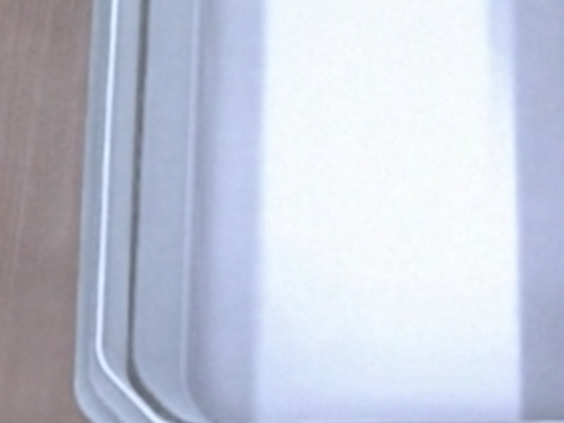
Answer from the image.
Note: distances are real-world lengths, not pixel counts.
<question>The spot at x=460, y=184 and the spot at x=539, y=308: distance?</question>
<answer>2.7 centimeters or so.</answer>
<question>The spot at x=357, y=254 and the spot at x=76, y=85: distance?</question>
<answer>14.2 centimeters or so.</answer>
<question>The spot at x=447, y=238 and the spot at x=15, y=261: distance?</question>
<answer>14.4 centimeters or so.</answer>
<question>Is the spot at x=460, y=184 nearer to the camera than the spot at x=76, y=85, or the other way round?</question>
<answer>The closer one is the spot at x=460, y=184.</answer>
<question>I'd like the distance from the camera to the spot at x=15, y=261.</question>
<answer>34.3 centimeters, roughly.</answer>
